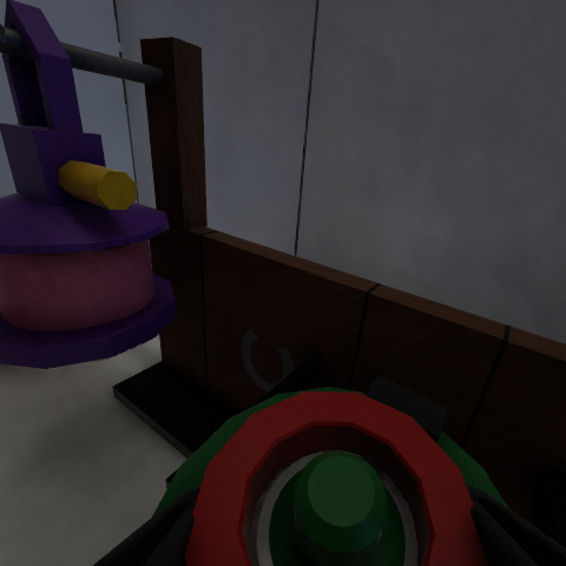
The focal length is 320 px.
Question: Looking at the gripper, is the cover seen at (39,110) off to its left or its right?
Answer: left

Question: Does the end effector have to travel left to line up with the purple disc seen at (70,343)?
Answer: yes

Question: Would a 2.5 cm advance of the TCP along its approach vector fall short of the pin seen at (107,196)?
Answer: yes

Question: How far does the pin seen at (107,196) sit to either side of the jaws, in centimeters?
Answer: left 9.6 cm

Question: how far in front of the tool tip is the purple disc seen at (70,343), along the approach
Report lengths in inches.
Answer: roughly 3.0 in

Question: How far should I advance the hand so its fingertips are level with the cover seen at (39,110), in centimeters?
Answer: roughly 7.5 cm

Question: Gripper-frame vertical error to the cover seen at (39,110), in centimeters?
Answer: up 15.2 cm

